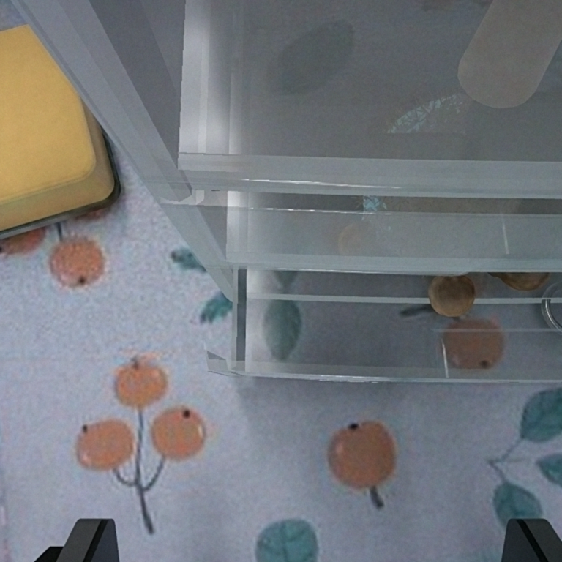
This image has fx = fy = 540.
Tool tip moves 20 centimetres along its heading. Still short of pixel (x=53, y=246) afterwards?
no
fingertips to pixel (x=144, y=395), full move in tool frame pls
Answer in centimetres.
In the end effector's own frame, reaching pixel (x=144, y=395) takes a move of 6.0 centimetres to the left, 1.5 centimetres down and 8.8 centimetres forward.
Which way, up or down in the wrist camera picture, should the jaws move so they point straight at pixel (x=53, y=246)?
It has to go up to point at pixel (x=53, y=246).
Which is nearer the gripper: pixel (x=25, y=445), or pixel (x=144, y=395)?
Pixel (x=144, y=395).
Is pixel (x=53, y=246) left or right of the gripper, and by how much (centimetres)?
Just about 10.2 centimetres to the left.
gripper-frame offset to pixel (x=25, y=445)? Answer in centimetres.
Using the gripper's own axes, the move from the fingertips to pixel (x=25, y=445) is 10.6 centimetres to the left, 3.2 centimetres down and 7.9 centimetres forward.
